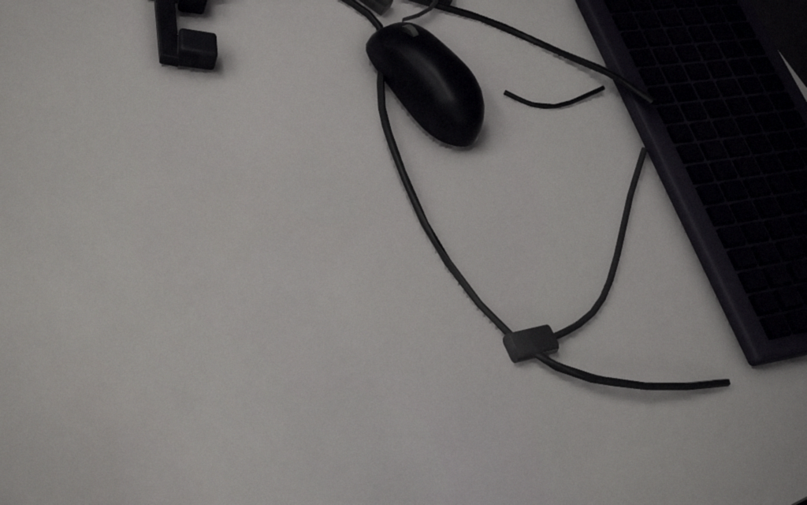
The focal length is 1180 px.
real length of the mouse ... 112 mm
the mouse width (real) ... 54 mm
